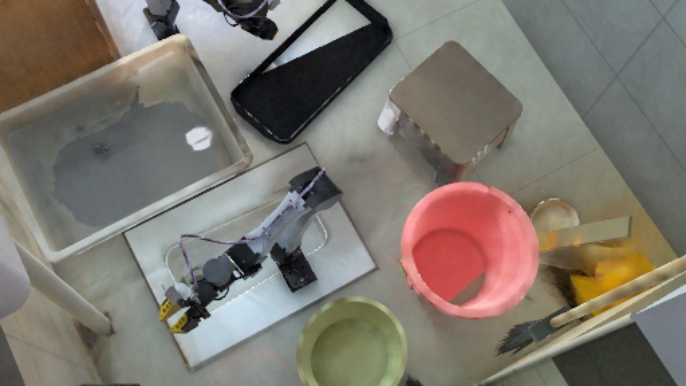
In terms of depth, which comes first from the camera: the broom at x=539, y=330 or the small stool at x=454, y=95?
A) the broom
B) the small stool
A)
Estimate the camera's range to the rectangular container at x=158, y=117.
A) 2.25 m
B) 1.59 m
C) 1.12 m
A)
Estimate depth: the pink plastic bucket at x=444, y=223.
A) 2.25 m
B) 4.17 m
A)
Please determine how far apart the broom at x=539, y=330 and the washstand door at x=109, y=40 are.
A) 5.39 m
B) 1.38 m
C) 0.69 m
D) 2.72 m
B)
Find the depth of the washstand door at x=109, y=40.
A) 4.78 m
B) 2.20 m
B)
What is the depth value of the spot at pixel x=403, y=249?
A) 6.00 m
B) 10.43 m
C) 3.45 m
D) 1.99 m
D)
